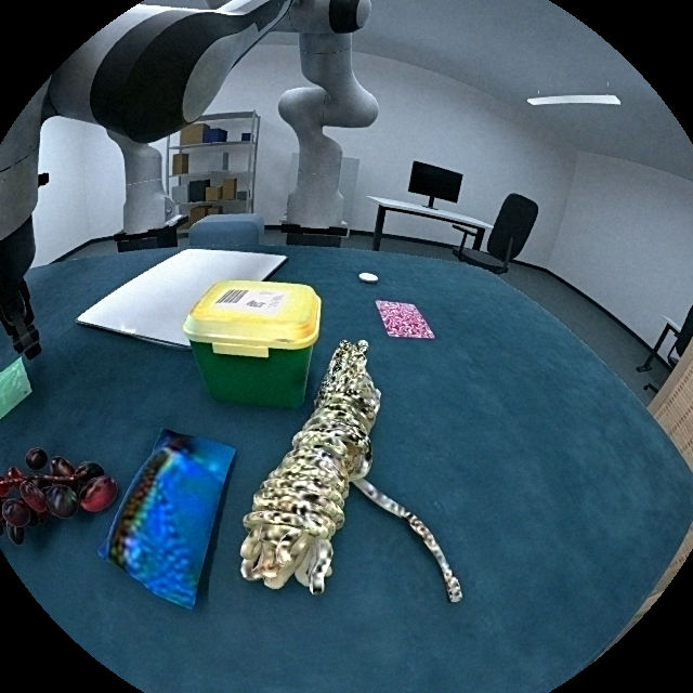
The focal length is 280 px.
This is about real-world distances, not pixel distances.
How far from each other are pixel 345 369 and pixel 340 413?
1.44 inches

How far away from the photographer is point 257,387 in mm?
177

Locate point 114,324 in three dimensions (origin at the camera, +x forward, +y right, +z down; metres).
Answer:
(0.237, -0.266, -0.025)

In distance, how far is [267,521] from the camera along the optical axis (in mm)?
94

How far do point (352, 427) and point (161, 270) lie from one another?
416 mm

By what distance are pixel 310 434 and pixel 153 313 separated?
25.6cm

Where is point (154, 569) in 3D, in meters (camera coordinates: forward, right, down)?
(0.071, -0.084, 0.097)

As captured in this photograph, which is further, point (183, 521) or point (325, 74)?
point (325, 74)

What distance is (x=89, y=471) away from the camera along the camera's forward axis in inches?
4.05

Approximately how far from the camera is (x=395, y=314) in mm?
337

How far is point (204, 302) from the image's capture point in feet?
0.532

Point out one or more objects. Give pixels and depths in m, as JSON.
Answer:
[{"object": "green tub", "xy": [273, 390], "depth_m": 0.179}, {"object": "blue packet", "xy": [166, 498], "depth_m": 0.100}, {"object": "dark red grapes", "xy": [105, 489], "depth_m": 0.100}, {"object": "playing card", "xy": [406, 319], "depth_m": 0.329}]

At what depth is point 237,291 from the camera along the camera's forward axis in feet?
0.582

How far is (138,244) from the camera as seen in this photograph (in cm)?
56.7

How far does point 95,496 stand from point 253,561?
101 mm

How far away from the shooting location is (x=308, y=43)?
0.967 feet

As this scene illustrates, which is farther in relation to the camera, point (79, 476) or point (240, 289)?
point (240, 289)
